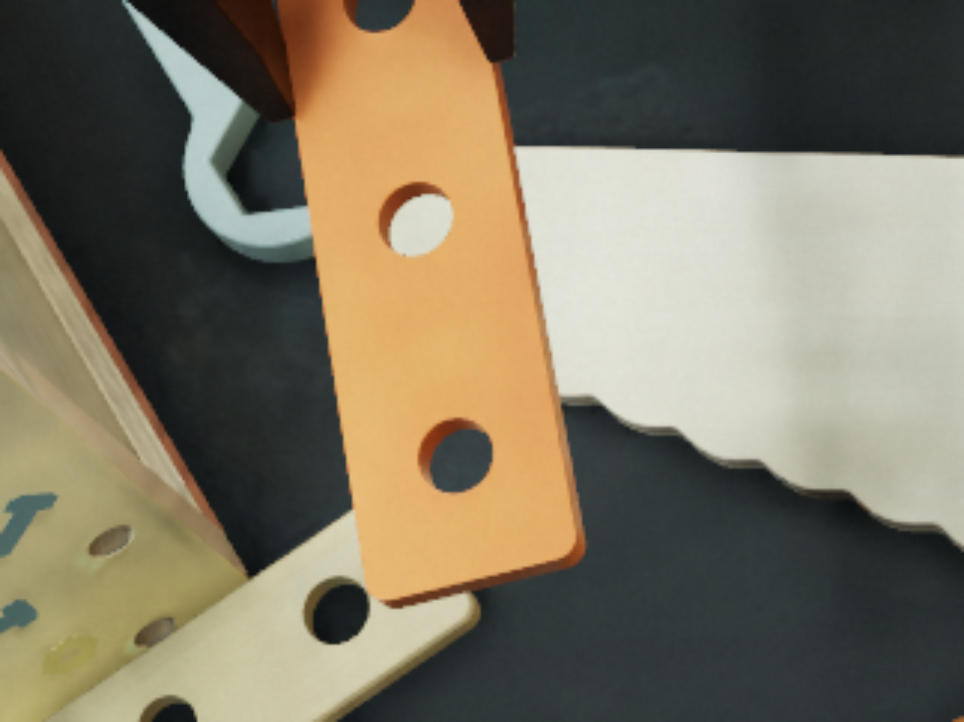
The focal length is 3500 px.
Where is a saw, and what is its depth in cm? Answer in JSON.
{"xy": [920, 395], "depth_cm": 57.9}
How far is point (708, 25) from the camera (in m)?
0.627
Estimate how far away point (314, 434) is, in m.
0.624
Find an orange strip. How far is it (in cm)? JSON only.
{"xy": [398, 329], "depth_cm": 50.1}
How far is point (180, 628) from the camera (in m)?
0.613
